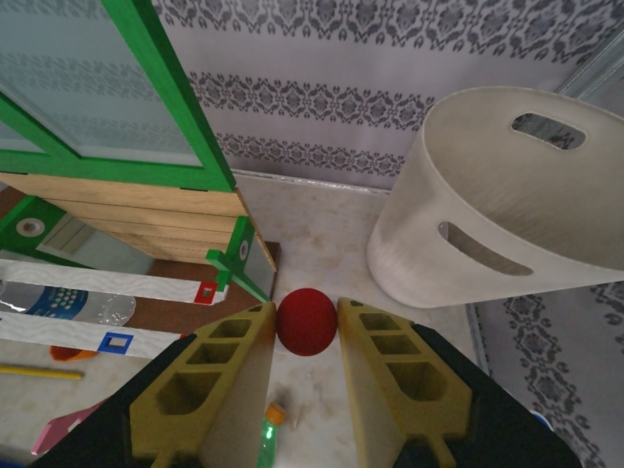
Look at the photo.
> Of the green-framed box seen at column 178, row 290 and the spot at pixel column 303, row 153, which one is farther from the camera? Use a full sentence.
Between the spot at pixel column 303, row 153 and the green-framed box seen at column 178, row 290, the one lying at greater depth is the spot at pixel column 303, row 153.
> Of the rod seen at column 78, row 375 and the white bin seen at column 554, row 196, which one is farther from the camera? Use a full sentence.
Between the white bin seen at column 554, row 196 and the rod seen at column 78, row 375, the one lying at greater depth is the rod.
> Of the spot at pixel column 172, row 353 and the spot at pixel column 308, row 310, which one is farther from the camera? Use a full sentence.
Between the spot at pixel column 308, row 310 and the spot at pixel column 172, row 353, the one lying at greater depth is the spot at pixel column 308, row 310.
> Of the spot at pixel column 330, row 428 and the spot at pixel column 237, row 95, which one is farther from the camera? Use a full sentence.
Between the spot at pixel column 237, row 95 and the spot at pixel column 330, row 428, the one lying at greater depth is the spot at pixel column 237, row 95.
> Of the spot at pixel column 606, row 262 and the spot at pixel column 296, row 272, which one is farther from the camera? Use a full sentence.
Between the spot at pixel column 296, row 272 and the spot at pixel column 606, row 262, the one lying at greater depth is the spot at pixel column 296, row 272.
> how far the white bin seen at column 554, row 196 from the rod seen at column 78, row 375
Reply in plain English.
Straight-line distance, the white bin seen at column 554, row 196 to the rod seen at column 78, row 375: 837 mm.
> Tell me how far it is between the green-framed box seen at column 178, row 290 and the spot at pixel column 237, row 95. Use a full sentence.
The green-framed box seen at column 178, row 290 and the spot at pixel column 237, row 95 sit about 424 mm from each other.
